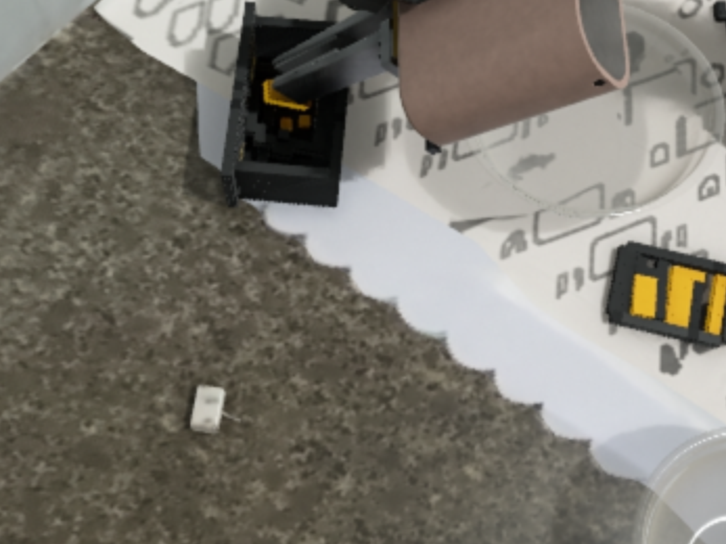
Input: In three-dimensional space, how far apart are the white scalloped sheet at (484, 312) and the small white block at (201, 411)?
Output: 18.3 centimeters
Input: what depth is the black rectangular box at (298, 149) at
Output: 56.3 centimeters
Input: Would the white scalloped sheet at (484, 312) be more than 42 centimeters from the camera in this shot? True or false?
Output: true
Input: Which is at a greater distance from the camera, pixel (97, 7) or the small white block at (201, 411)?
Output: pixel (97, 7)
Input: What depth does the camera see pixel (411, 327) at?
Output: 54.7 centimeters
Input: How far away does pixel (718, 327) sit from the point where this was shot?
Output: 55.0 centimeters
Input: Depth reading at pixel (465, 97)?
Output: 41.5 centimeters
